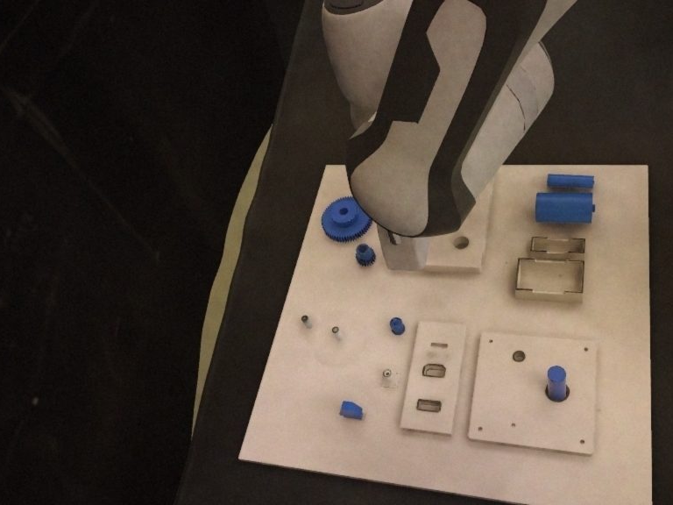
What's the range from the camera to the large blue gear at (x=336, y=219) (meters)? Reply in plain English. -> That's 0.797 metres.
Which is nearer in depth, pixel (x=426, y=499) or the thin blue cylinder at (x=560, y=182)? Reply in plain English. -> Looks like pixel (x=426, y=499).
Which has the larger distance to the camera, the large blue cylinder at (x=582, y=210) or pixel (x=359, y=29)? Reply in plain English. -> The large blue cylinder at (x=582, y=210) is farther.
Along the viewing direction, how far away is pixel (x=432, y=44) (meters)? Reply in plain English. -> 0.348 metres from the camera.
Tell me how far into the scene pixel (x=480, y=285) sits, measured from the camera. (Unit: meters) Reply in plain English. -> Depth: 0.720 metres.
